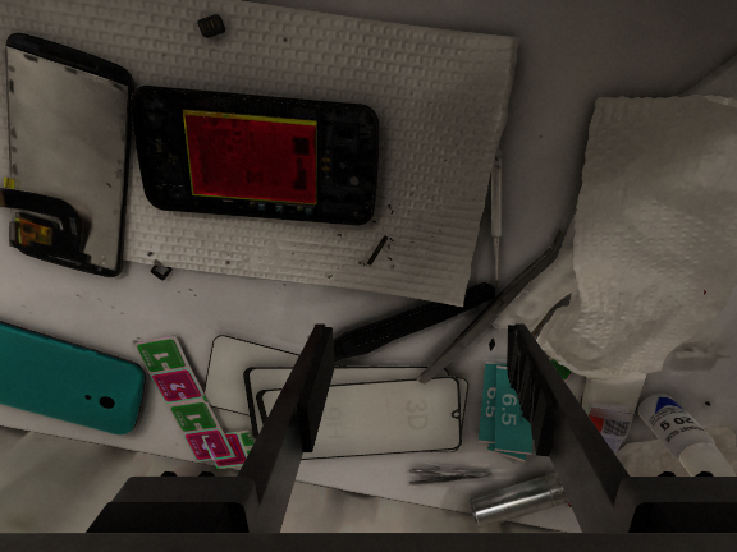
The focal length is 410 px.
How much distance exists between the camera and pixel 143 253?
0.284 metres

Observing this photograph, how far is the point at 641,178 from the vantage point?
22.9 centimetres

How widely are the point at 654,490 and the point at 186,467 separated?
39.1 cm

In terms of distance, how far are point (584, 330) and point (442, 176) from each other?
0.478 feet

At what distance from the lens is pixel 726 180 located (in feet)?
0.753

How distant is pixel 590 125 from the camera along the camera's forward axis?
0.227 meters

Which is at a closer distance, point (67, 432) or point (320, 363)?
point (320, 363)

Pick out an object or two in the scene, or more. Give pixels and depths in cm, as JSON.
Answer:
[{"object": "teal phone", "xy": [111, 389], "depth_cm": 31.9}, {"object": "long tweezers", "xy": [502, 297], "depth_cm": 26.8}, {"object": "white paper towel", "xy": [699, 214], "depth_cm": 23.5}, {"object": "white glue bottle", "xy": [655, 415], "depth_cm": 28.5}]

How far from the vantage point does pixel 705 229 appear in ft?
0.790

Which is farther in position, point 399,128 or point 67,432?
point 67,432

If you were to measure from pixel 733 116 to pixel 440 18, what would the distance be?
0.584 ft

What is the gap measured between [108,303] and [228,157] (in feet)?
0.477

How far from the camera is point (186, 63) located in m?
0.239

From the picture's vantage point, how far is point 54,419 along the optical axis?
34.9 cm

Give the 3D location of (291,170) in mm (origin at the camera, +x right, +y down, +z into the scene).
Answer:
(-45, -64, 249)

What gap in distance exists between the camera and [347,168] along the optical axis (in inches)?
9.86

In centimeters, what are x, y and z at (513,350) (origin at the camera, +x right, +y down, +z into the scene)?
(5.6, 2.9, 15.2)
